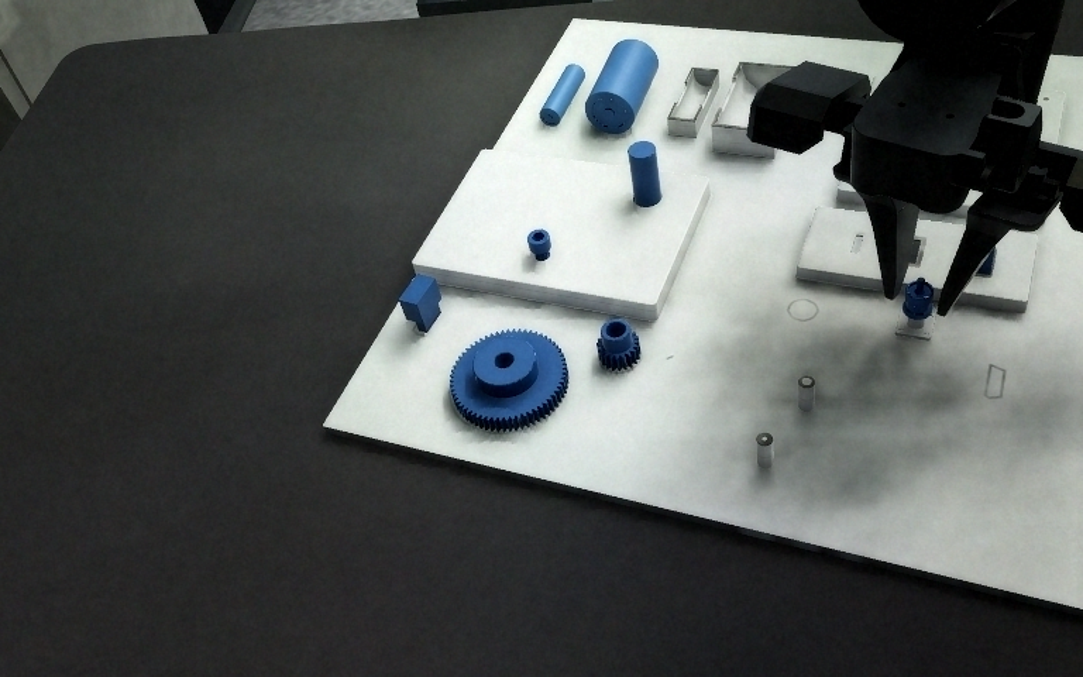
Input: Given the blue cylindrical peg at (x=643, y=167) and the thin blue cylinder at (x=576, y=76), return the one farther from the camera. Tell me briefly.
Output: I'd go with the thin blue cylinder.
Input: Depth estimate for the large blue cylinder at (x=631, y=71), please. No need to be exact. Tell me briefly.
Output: Around 71 cm.
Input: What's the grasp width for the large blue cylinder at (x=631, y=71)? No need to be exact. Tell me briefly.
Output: Something like 3 cm.
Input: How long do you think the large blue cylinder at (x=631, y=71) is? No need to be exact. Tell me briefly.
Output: Around 7 cm long.
